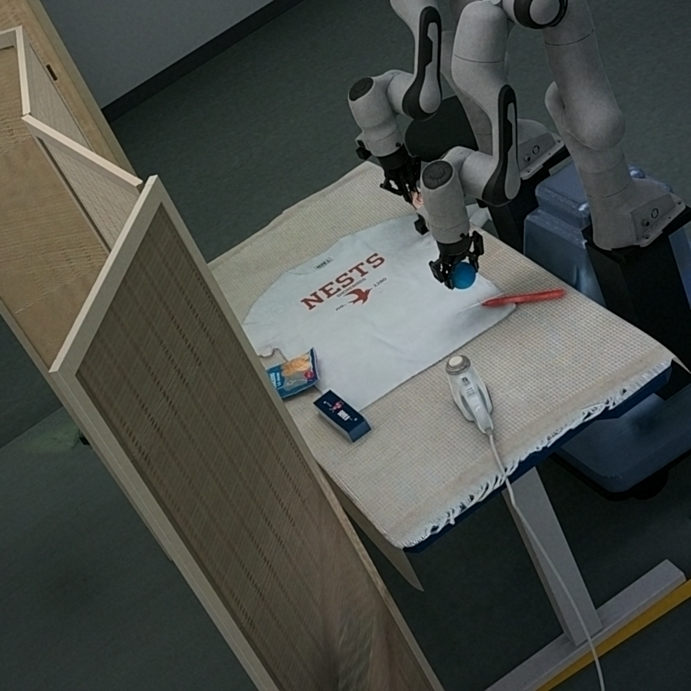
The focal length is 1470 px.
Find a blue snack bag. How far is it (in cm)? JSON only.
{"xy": [303, 378], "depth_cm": 341.8}
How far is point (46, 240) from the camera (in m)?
3.58
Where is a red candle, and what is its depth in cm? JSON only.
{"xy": [500, 300], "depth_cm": 340.8}
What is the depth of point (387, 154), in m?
3.53
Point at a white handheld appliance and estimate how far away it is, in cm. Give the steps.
Pixel: (471, 406)
Edge pixels: (454, 402), (488, 390)
Span in pixels = √((488 − 454)² + (402 − 390)²) = 36 px
Real span ≈ 7.7 cm
Depth = focal length × real span ÷ span in pixels = 1470 × 7.7 ÷ 36 = 314.4 cm
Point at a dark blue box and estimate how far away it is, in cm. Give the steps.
Pixel: (350, 417)
Edge pixels: (333, 425), (350, 405)
Span in pixels = √((350 − 333)² + (425 − 405)²) = 26 px
Real span ≈ 6.0 cm
Depth = focal length × real span ÷ span in pixels = 1470 × 6.0 ÷ 26 = 339.2 cm
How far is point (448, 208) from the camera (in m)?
3.13
